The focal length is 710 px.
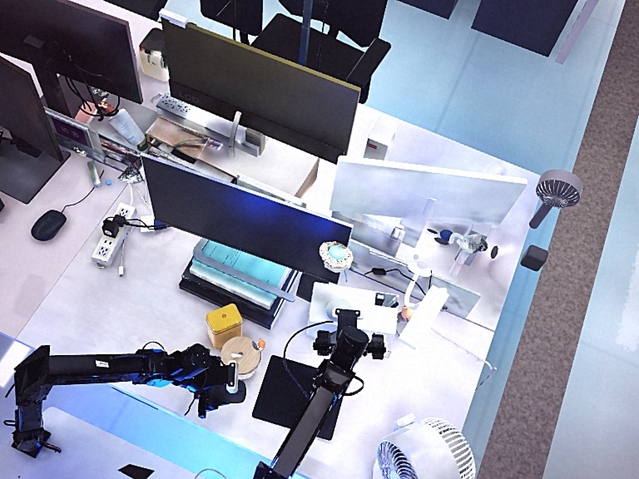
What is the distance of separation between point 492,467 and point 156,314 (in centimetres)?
139.2

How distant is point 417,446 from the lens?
1.556 m

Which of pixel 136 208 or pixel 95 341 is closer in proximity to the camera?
pixel 95 341

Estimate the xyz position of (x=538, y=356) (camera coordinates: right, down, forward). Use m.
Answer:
(0.868, 0.463, 2.802)

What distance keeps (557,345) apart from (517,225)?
859 mm

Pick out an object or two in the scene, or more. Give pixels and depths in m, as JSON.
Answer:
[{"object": "black book", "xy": [267, 319], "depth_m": 1.944}, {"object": "wired mouse", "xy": [56, 220], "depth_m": 2.029}, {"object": "monitor", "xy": [246, 219], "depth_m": 1.718}, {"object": "white power strip", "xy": [106, 254], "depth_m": 1.987}]

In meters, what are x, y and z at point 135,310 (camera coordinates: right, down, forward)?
(-0.508, 0.196, 1.950)

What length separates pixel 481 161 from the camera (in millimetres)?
2300

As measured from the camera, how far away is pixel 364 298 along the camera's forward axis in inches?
74.79

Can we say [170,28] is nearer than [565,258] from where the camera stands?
Yes

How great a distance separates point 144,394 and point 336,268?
63.5cm

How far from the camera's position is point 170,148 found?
2.118 meters

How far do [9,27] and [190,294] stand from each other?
0.905 meters

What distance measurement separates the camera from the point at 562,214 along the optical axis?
10.293ft

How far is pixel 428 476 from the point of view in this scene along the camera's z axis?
1522 millimetres

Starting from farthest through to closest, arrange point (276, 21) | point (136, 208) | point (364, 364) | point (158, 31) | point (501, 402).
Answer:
point (276, 21), point (501, 402), point (158, 31), point (136, 208), point (364, 364)

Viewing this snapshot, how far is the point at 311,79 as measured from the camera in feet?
5.736

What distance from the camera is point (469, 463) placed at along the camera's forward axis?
1575 millimetres
